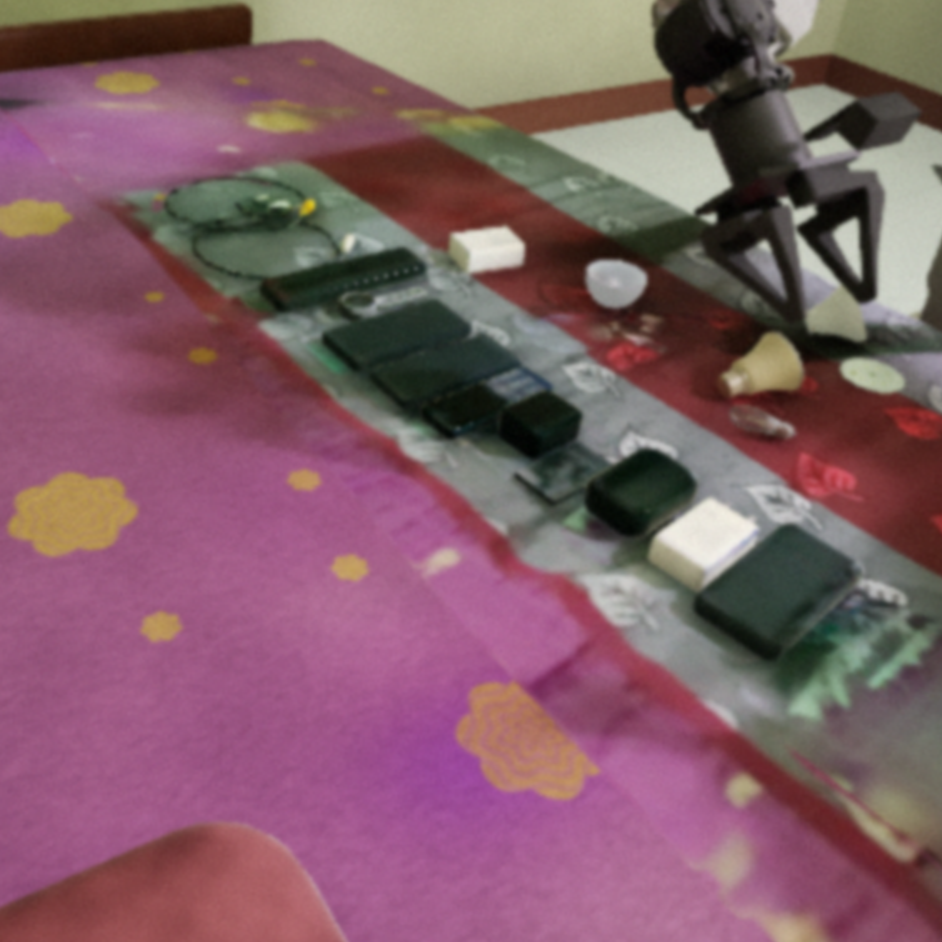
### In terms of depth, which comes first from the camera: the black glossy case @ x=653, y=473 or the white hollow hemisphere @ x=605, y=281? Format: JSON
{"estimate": "black glossy case"}

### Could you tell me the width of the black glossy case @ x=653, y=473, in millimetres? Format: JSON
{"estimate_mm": 58}

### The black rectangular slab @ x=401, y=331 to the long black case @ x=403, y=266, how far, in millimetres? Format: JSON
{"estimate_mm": 119}

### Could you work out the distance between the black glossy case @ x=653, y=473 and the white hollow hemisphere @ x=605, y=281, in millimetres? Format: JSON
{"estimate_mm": 337}

